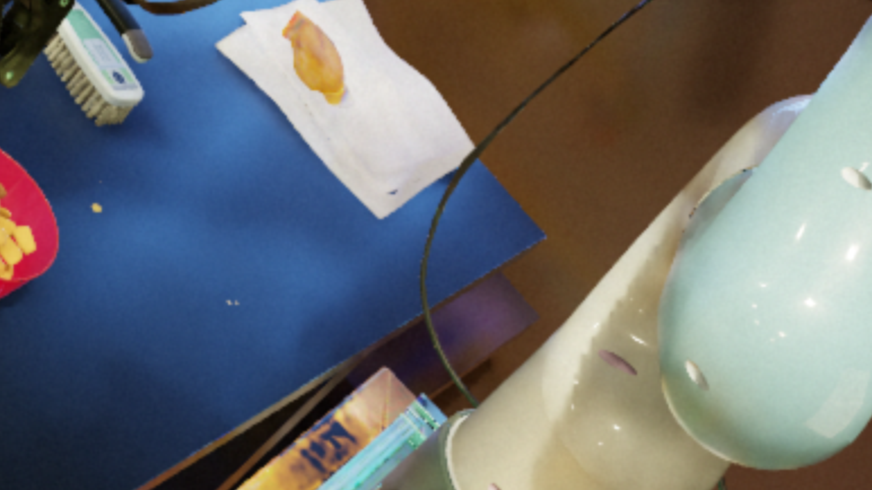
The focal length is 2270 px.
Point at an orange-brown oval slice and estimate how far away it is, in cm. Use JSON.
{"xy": [328, 64], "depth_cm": 180.2}
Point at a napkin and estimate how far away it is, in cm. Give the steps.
Location: (425, 145)
Endpoints: (275, 7), (433, 180)
Apparent size = √((433 - 275)² + (180 - 7)²) = 234 px
Actual size ≈ 18.8 cm
Distance = focal length × actual size / apparent size = 2270 × 18.8 / 234 = 182.4 cm
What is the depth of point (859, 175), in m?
0.98
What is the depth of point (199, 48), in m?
1.72
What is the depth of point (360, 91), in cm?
182.9
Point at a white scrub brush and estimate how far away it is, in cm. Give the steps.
Location: (109, 105)
Endpoints: (65, 86), (115, 49)
Apparent size = √((115 - 65)² + (86 - 49)²) = 62 px
Actual size ≈ 4.4 cm
Distance = focal length × actual size / apparent size = 2270 × 4.4 / 62 = 161.1 cm
